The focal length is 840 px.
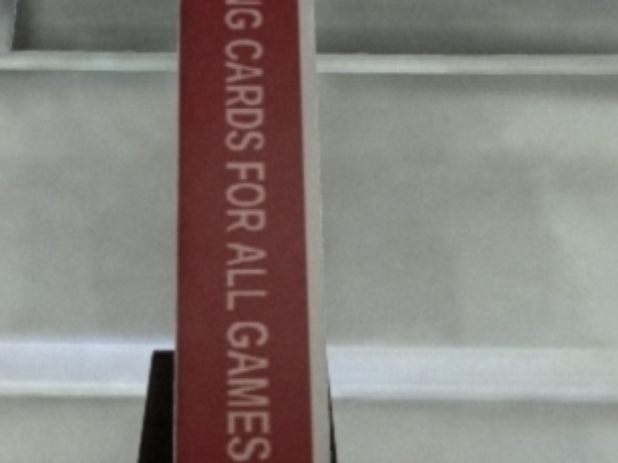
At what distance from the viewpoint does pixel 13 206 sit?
206mm

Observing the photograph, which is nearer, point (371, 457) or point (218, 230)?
point (218, 230)

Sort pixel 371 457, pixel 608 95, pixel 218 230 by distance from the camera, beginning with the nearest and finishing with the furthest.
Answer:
pixel 218 230, pixel 371 457, pixel 608 95

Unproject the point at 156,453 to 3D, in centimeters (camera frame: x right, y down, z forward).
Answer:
(-1.9, 2.7, 10.1)

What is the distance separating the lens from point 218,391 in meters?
0.088

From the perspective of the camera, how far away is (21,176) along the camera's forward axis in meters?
0.208

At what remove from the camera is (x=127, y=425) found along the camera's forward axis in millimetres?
199

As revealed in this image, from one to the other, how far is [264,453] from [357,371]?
0.383 ft

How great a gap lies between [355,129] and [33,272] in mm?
89

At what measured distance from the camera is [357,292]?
0.204 meters

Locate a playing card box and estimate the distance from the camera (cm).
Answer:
(262, 441), 8.7 cm

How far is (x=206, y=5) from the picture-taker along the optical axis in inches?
4.04

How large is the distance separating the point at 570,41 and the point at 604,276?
65 millimetres

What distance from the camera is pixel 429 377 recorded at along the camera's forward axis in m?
0.203

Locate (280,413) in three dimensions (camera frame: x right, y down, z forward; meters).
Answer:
(-0.003, 0.019, 0.088)

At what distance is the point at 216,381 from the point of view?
89 millimetres

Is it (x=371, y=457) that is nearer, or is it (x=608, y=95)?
(x=371, y=457)

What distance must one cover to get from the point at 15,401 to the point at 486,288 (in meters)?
0.118
